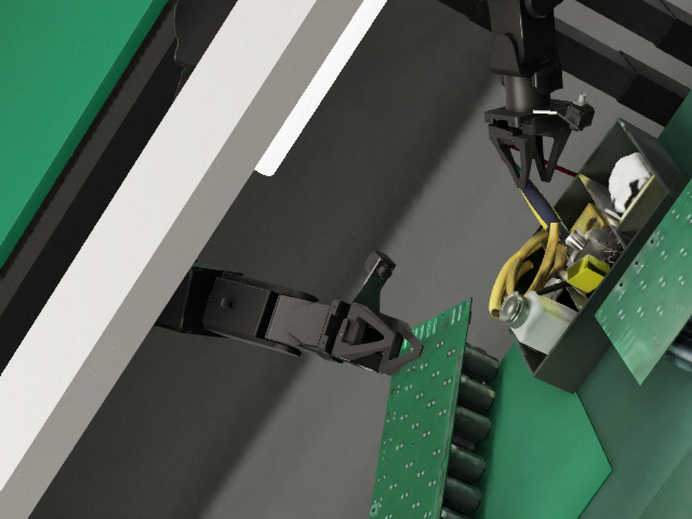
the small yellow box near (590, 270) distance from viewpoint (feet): 10.6
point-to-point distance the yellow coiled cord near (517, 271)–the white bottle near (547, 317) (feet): 0.5
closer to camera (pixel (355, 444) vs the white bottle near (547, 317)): white bottle near (547, 317)
